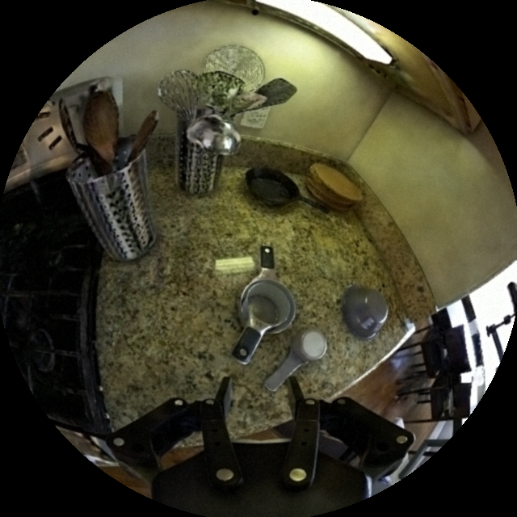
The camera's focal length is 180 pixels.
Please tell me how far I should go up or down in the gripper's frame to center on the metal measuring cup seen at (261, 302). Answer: According to the wrist camera, the metal measuring cup seen at (261, 302) sits relative to the claw's center line at 5.6 centimeters up.
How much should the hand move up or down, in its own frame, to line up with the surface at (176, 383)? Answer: The TCP, moving up or down in gripper coordinates to center on the surface at (176, 383), needs to go 6.3 centimeters down.
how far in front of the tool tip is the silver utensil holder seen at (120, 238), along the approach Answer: For the fingertips to be even with the silver utensil holder seen at (120, 238), the arm must advance 7.2 centimeters.
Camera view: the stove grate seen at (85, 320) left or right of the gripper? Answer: In the photo, the stove grate seen at (85, 320) is found to the left of the gripper.
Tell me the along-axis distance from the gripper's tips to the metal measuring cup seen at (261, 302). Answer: The metal measuring cup seen at (261, 302) lies ahead of the gripper tips, along the gripper axis, by 17.1 centimeters.
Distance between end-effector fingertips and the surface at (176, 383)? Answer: The surface at (176, 383) lies roughly 16.0 centimeters from the fingertips.
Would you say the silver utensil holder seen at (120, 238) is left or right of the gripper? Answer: Aligning the TCP with the silver utensil holder seen at (120, 238) requires a shift to the left.
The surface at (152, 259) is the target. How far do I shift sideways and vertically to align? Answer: The lateral and vertical move bringing the gripper in line with the surface at (152, 259) is 19.2 centimeters to the left and 12.6 centimeters up.
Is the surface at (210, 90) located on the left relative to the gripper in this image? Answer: Yes
